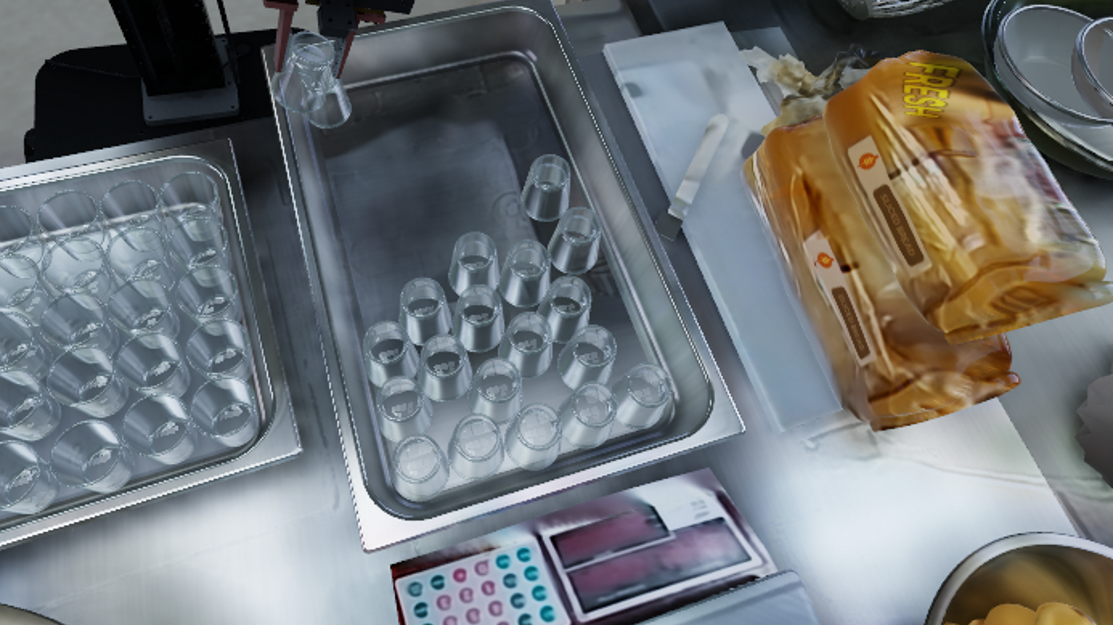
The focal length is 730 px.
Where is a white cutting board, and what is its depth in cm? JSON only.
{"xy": [662, 98], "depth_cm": 89.7}
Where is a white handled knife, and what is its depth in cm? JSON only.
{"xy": [715, 134], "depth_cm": 85.9}
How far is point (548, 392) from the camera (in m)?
0.69
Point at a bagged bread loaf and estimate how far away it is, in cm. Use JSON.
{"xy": [988, 261], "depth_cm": 57.7}
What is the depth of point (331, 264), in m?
0.73
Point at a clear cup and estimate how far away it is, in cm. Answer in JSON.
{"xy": [312, 87], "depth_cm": 66.3}
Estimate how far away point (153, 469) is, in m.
0.63
